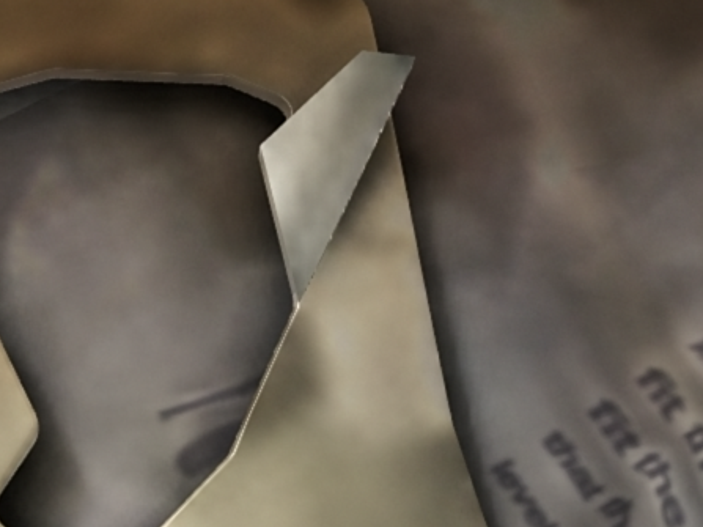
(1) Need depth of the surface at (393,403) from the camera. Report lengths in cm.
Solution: roughly 12.8 cm
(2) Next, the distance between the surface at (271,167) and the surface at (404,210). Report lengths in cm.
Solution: roughly 1.1 cm
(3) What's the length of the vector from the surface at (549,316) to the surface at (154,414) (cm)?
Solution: roughly 3.2 cm
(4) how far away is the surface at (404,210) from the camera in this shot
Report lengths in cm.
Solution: roughly 13.6 cm
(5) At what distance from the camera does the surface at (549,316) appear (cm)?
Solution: roughly 14.2 cm
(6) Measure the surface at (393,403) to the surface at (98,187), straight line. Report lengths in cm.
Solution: roughly 3.0 cm
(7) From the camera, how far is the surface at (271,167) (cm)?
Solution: roughly 13.3 cm
